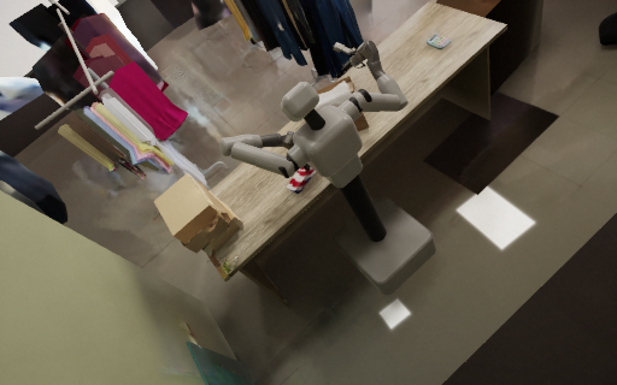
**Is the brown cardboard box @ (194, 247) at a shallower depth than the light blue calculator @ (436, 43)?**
yes

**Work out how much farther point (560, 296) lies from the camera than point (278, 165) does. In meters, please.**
approx. 0.46 m

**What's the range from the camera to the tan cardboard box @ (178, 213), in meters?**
approx. 2.01 m

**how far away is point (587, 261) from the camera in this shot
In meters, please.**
approx. 2.26 m

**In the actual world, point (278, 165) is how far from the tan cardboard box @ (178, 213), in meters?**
approx. 0.64 m

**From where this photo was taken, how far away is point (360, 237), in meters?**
approx. 2.59 m

